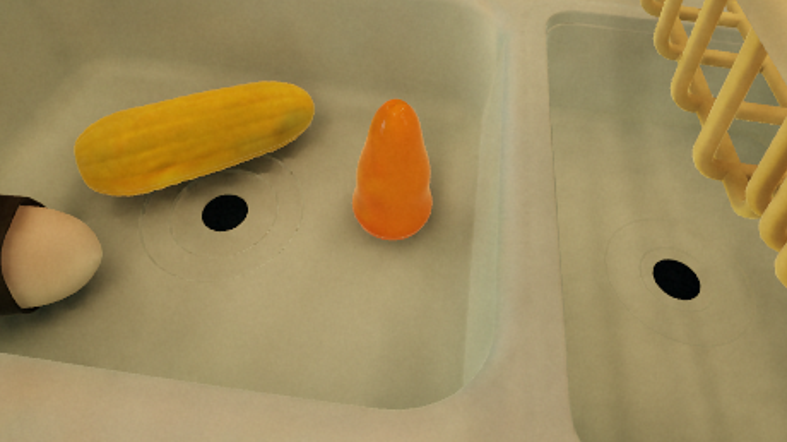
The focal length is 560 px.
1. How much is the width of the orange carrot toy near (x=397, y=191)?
27 mm.
